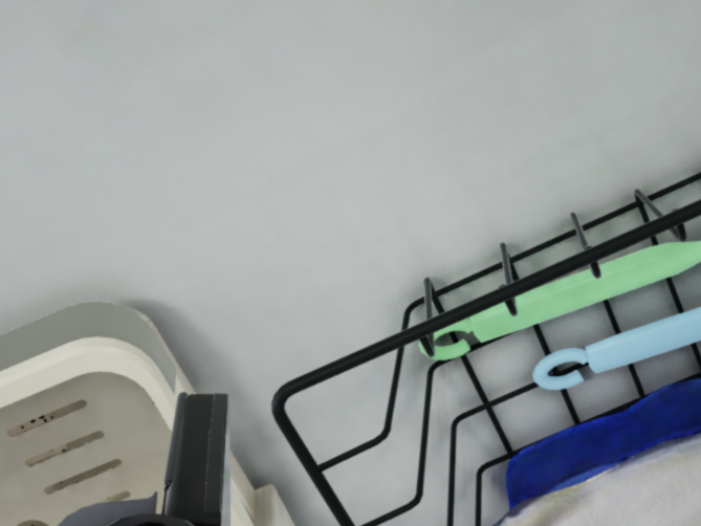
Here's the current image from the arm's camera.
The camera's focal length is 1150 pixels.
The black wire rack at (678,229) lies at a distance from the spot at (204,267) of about 17.6 cm.
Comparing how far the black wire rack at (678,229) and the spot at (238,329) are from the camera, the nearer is the black wire rack at (678,229).
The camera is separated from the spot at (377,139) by 42.3 cm.
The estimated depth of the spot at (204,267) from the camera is 43.9 cm.
